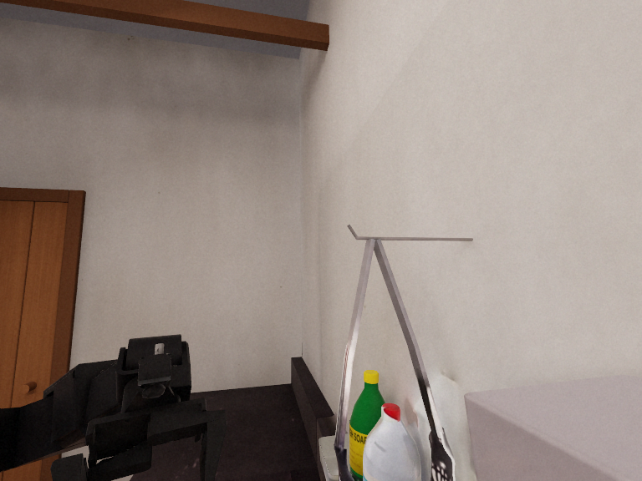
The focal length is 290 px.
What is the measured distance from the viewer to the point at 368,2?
724 millimetres

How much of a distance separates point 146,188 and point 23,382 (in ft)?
3.760

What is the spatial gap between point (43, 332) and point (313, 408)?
147.7 centimetres

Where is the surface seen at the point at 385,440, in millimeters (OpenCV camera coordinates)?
(101, 313, 452)

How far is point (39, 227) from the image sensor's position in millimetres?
1552

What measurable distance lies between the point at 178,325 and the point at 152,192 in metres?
0.792

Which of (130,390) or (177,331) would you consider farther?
(177,331)

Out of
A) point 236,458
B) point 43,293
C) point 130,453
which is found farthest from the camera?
point 43,293

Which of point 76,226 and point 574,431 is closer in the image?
point 574,431

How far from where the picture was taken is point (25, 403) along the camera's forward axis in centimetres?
143.7

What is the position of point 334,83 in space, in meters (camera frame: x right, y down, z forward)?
(0.050, -0.569, 1.044)

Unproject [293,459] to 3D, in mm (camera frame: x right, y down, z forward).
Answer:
(-93, 752, 990)

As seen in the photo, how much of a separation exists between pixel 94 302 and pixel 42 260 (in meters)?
0.337

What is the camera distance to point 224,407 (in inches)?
55.79

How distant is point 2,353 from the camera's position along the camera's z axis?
4.742ft

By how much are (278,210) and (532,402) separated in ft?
5.805

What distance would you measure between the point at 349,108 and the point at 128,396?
84.9cm

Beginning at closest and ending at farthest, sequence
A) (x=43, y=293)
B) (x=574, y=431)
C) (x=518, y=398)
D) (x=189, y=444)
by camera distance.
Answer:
(x=574, y=431), (x=518, y=398), (x=189, y=444), (x=43, y=293)

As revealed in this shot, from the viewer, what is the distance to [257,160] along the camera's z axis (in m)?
1.871

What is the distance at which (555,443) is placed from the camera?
0.112 meters

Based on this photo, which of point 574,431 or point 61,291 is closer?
point 574,431

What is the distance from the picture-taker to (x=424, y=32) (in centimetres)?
47.3

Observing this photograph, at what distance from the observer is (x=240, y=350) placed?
1.694m
